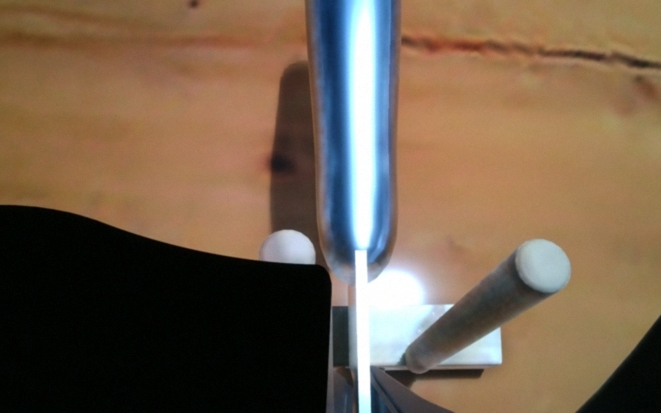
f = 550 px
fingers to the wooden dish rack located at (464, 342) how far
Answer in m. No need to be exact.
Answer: 0.03 m
